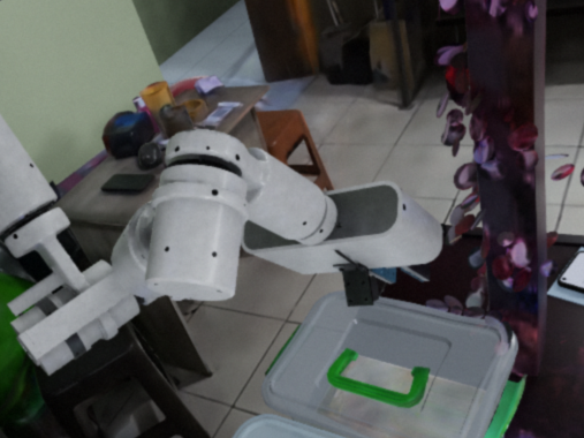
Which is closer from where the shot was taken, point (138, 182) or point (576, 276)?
point (576, 276)

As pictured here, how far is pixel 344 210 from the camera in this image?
513mm

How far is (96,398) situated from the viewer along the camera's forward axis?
5.302ft

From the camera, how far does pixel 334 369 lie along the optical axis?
0.683 metres

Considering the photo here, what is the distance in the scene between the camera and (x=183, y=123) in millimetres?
1892

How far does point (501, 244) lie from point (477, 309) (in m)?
0.088

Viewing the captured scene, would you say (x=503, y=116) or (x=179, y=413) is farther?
(x=179, y=413)

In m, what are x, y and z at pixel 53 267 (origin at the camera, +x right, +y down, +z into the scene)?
(-0.243, 0.050, 0.606)

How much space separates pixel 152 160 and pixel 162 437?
0.848 m

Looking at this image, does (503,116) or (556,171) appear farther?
(556,171)

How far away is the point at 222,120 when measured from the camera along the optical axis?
2.031 meters

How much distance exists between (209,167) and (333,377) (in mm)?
365

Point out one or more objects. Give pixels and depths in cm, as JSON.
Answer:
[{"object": "floral decoration", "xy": [483, 156], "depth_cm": 57.2}, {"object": "container lid", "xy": [439, 420], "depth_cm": 59.6}, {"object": "dark plastic stool", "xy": [85, 383], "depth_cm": 158.1}]

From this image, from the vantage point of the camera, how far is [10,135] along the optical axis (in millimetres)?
590

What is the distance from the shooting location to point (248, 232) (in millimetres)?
569

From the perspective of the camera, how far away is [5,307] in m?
1.744

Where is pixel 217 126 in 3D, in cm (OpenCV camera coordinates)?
(-24.6, -30.2, 200.4)

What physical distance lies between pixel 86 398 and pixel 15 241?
3.803ft
